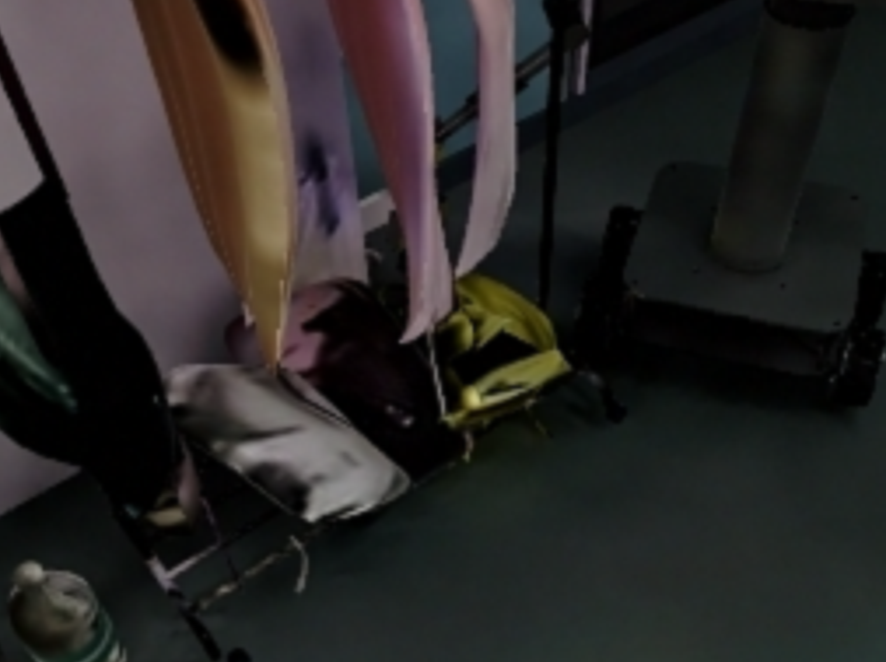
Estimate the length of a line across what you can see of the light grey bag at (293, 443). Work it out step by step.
True size ≈ 45.5 cm
Edge pixels: (185, 366), (379, 504)
Size in pixels = sqrt((379 - 185)^2 + (504 - 366)^2) = 238 px
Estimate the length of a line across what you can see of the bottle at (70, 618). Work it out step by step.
True size ≈ 14.0 cm
Edge pixels: (31, 651), (95, 599)
Size in pixels = sqrt((95 - 31)^2 + (651 - 599)^2) = 82 px
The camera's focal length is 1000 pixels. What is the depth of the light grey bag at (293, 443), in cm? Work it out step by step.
Distance from the camera = focal length * true size / size in pixels = 1000 * 45.5 / 238 = 191.2 cm
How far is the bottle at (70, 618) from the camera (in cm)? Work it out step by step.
Distance from the camera = focal length * true size / size in pixels = 1000 * 14.0 / 82 = 170.7 cm
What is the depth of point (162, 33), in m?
1.35
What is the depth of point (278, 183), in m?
1.26
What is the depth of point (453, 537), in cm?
213.2
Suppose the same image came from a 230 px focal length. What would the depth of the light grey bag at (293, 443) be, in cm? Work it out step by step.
Distance from the camera = focal length * true size / size in pixels = 230 * 45.5 / 238 = 44.0 cm
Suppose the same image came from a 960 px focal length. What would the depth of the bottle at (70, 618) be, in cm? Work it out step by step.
Distance from the camera = focal length * true size / size in pixels = 960 * 14.0 / 82 = 163.9 cm
